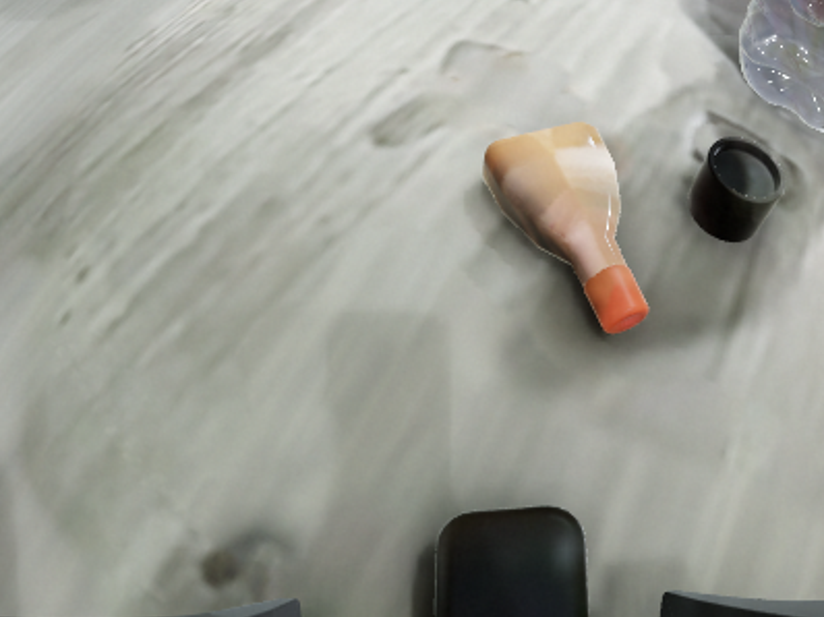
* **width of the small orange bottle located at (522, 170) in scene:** 1.2 in
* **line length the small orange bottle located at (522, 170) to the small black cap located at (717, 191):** 2.1 in
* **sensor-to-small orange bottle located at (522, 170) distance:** 5.8 in
